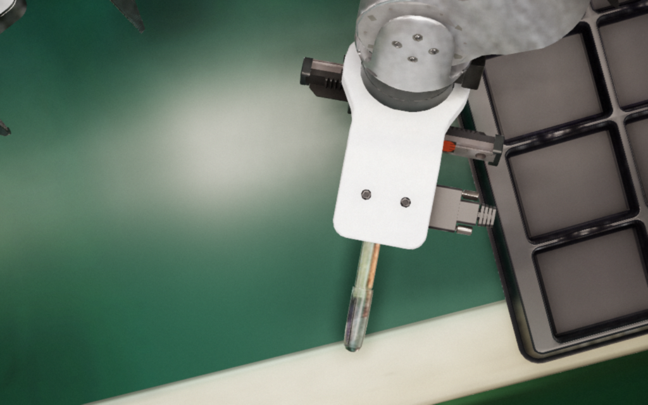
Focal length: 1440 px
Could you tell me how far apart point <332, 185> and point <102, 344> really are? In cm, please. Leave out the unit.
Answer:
17.1
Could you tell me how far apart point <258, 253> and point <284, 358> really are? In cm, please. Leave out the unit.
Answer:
6.6
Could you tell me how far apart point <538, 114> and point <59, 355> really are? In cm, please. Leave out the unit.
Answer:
32.7
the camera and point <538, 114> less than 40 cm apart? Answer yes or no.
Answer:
No.
